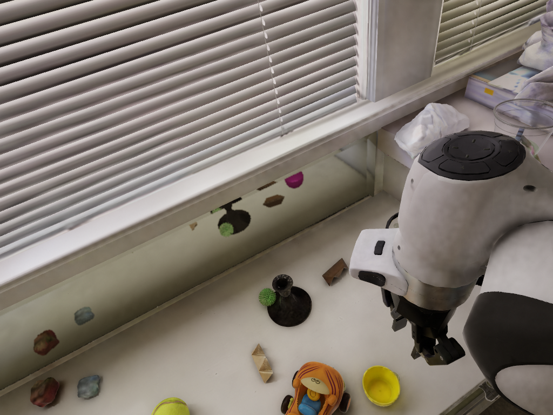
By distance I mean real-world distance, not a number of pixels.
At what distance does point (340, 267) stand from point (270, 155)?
0.295 meters

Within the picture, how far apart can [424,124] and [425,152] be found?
41.9 centimetres

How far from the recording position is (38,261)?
1.654 ft

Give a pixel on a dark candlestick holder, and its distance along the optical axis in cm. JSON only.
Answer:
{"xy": [290, 310], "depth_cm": 66.6}

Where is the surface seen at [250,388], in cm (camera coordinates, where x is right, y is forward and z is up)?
(-4.8, 58.9, -32.8)

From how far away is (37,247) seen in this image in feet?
1.734

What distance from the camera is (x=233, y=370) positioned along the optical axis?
617 mm

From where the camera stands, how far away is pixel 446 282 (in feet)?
1.003

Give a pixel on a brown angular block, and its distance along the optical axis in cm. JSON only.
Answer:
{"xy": [329, 276], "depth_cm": 70.4}

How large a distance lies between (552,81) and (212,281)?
2.570 ft

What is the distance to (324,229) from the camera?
83.0 centimetres

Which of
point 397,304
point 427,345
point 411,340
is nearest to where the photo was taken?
point 397,304

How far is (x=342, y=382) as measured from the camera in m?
0.529

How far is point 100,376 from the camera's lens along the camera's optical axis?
65.4 centimetres

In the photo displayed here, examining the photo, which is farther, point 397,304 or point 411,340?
point 411,340

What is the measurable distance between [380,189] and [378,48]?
0.388 m

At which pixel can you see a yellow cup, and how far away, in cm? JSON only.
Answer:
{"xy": [377, 390], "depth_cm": 54.9}

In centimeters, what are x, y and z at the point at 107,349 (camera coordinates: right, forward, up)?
(-36.0, 69.3, -30.4)

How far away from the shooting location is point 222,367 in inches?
24.58

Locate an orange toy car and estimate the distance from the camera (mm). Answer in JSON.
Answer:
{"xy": [316, 399], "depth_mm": 514}

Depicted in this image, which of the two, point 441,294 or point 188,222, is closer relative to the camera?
point 441,294
